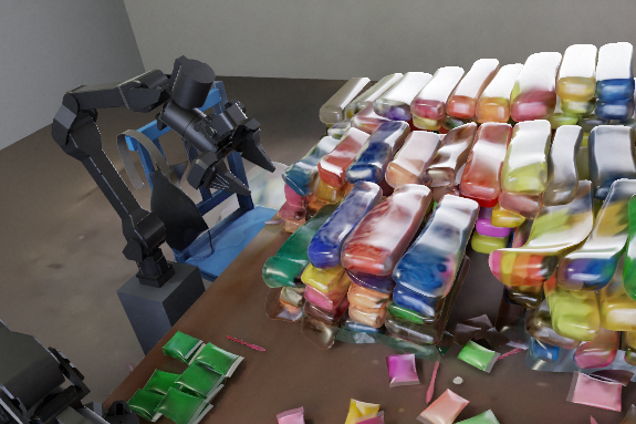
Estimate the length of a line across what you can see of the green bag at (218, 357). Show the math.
Actual size ≈ 7.1 cm
Endpoints: (202, 349), (235, 367)
Size in the image = sqrt((235 - 202)^2 + (367 - 349)^2) = 38 px
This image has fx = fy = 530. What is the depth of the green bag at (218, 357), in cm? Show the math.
Distance = focal length * actual size / size in the image = 530 * 7.1 / 38 = 99.0 cm
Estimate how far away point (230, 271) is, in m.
1.24
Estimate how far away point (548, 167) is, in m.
1.03
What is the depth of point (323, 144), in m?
1.36
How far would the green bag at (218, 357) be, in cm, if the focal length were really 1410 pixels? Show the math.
Distance = focal length * actual size / size in the image = 1410 * 7.1 / 38 = 263.4 cm
